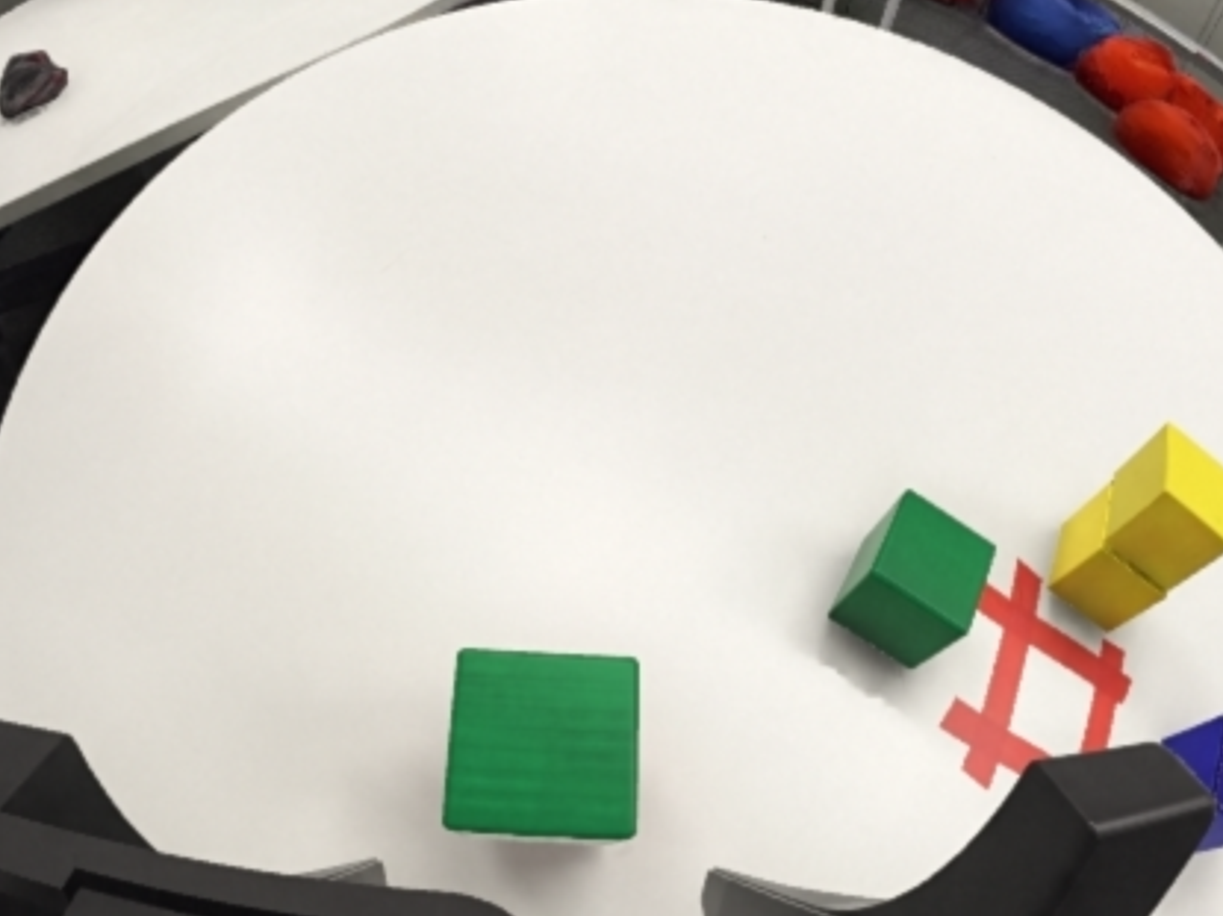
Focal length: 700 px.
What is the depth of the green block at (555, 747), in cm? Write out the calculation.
Physical size ~ 4.9 cm
Endpoints: (448, 742), (639, 751)
Apparent size = sqrt((639 - 448)**2 + (751 - 742)**2) = 191 px
Distance = focal length * physical size / apparent size = 700 * 4.9 / 191 = 18.0 cm
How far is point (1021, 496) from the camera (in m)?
0.34
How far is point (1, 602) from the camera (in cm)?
28.9
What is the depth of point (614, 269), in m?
0.40
